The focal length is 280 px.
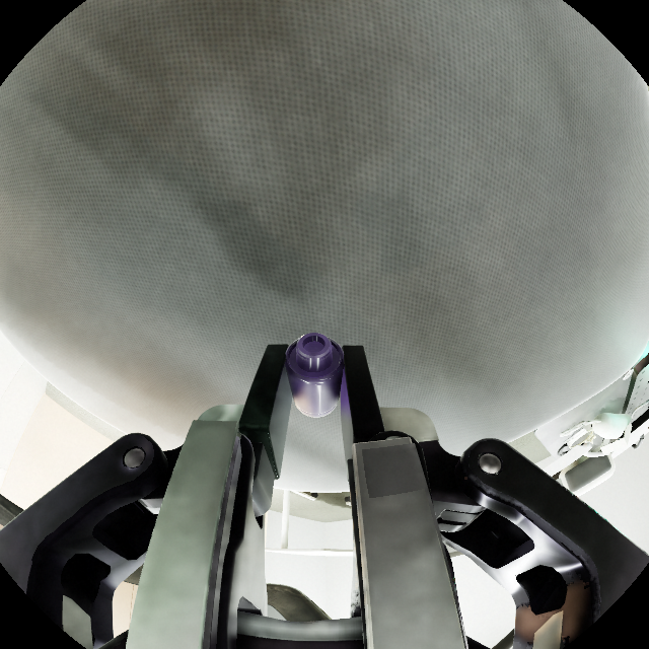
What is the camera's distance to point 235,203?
79 millimetres

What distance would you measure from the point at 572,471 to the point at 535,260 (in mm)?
604

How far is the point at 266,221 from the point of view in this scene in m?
0.084

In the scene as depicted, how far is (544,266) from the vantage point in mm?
91

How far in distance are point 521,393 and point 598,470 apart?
1.701 feet

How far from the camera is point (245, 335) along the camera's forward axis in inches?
4.62

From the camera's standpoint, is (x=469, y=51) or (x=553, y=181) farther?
(x=553, y=181)

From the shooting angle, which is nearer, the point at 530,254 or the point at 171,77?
the point at 171,77

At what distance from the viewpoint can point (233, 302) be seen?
0.106 meters

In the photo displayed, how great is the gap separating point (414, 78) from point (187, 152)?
7.0 centimetres

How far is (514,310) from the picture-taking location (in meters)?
0.106

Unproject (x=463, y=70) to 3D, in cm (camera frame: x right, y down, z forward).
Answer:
(4.1, -7.4, 4.9)

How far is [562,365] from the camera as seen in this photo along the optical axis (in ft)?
0.425

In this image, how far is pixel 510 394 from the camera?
5.74 inches

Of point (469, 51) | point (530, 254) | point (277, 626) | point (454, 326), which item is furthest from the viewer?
point (454, 326)

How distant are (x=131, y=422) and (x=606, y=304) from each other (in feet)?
1.168

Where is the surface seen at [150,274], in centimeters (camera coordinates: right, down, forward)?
(-6.9, -2.0, 9.5)
